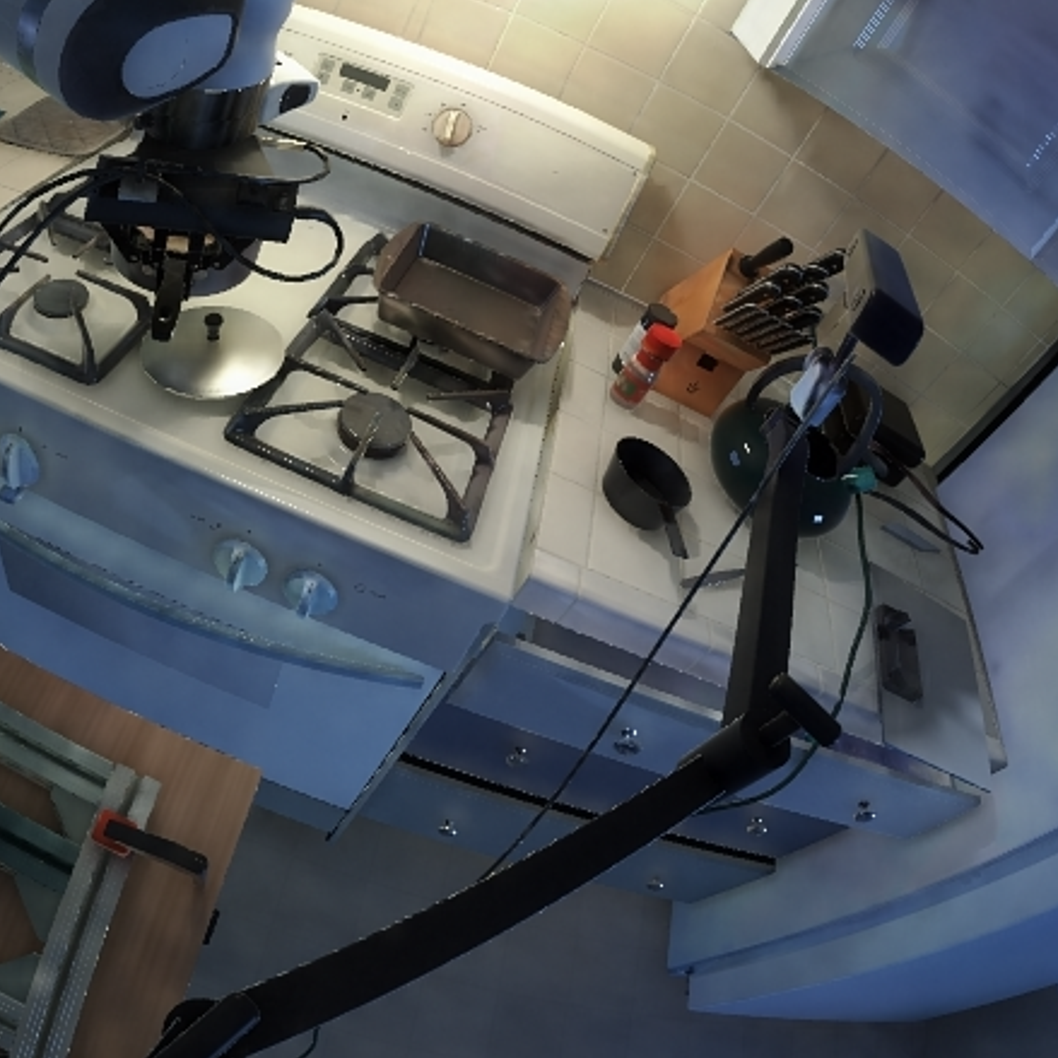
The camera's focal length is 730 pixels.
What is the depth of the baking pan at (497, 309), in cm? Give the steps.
Real size ≈ 23.9 cm
Opposite edges: (378, 258), (563, 340)
Size in pixels = √((563 - 378)² + (340 - 258)²) = 202 px
Distance = focal length × real size / size in pixels = 730 × 23.9 / 202 = 86.4 cm
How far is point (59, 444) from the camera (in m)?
0.596
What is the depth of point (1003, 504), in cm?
102.4
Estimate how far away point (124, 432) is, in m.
0.594
